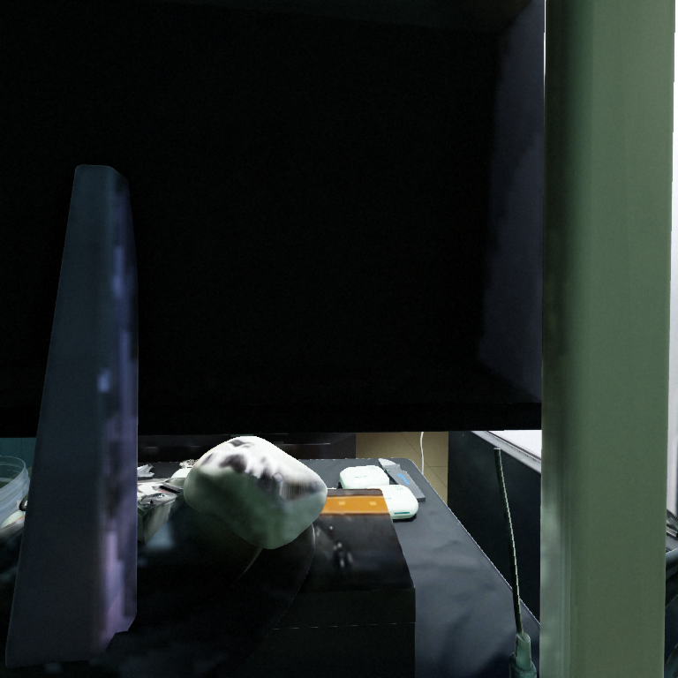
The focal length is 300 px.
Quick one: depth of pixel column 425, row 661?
0.18 metres, roughly.

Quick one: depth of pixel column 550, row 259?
0.12 metres, roughly.

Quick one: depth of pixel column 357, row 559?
0.18 metres, roughly.

